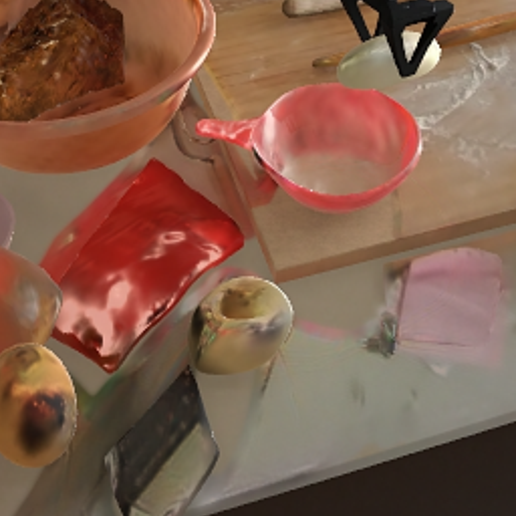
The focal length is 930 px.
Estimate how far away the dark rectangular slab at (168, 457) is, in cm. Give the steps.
Actual size ≈ 7.5 cm
Edges: (133, 425), (201, 487)
Size in pixels = √((201 - 133)² + (487 - 425)²) = 92 px
Distance from the camera = focal length × actual size / size in pixels = 930 × 7.5 / 92 = 75.8 cm
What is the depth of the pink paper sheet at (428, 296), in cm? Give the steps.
Actual size ≈ 10.3 cm
Edges: (384, 296), (497, 296)
Size in pixels = 497 - 384 = 113 px
Distance from the camera = focal length × actual size / size in pixels = 930 × 10.3 / 113 = 84.8 cm
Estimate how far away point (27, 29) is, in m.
1.109
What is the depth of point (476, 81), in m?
1.068
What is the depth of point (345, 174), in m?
0.959
